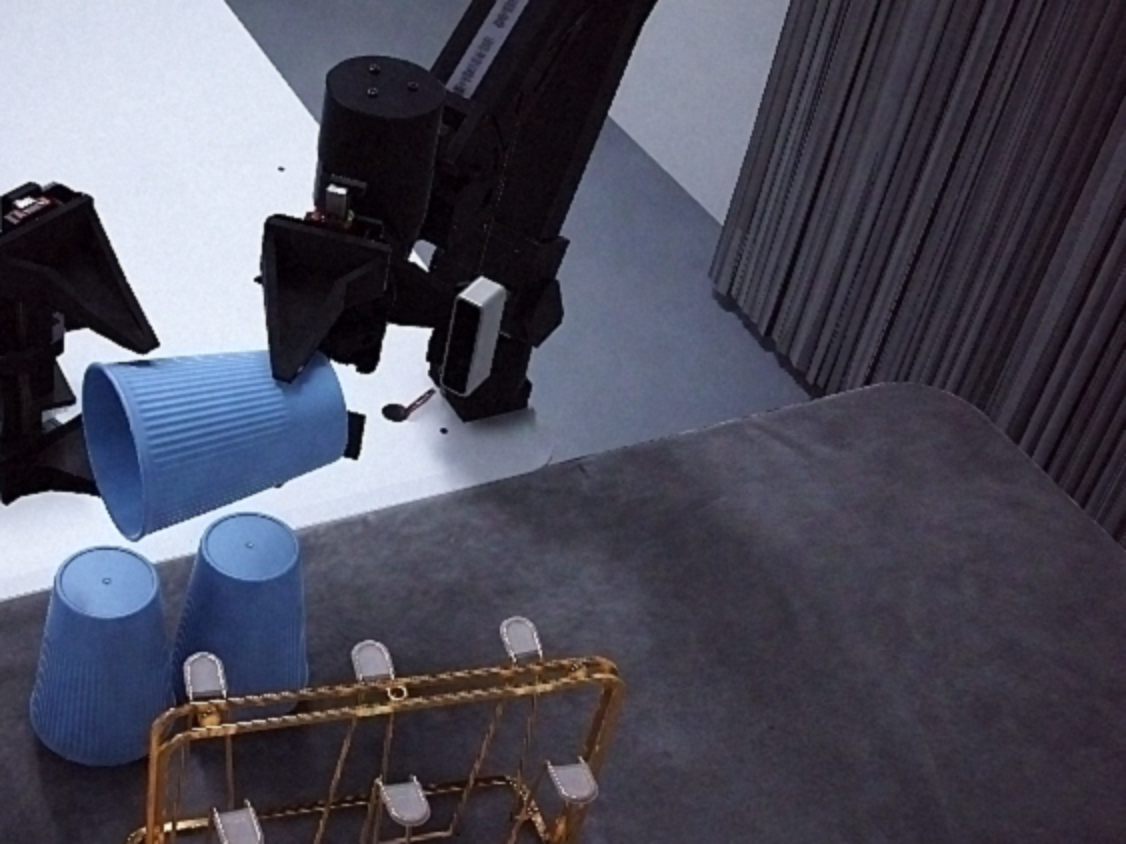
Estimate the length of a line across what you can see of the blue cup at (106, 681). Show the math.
True span ≈ 12.6 cm
Edge pixels: (90, 765), (132, 550)
Span in the image = sqrt((132 - 90)^2 + (765 - 550)^2) = 219 px
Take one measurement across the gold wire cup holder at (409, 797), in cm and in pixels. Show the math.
True span ≈ 21.3 cm
Edge pixels: (148, 787), (597, 787)
Span in the image = 597 - 148 = 449 px
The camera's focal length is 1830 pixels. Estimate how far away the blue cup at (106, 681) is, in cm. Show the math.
Distance from the camera = focal length * true span / span in the image = 1830 * 12.6 / 219 = 105.3 cm
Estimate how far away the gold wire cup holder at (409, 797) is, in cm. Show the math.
Distance from the camera = focal length * true span / span in the image = 1830 * 21.3 / 449 = 86.8 cm
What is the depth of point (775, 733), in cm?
110.2
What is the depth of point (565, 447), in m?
2.453
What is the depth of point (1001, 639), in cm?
118.4
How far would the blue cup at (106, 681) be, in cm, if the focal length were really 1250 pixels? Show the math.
Distance from the camera = focal length * true span / span in the image = 1250 * 12.6 / 219 = 71.9 cm
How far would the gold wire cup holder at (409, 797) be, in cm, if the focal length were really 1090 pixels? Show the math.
Distance from the camera = focal length * true span / span in the image = 1090 * 21.3 / 449 = 51.7 cm
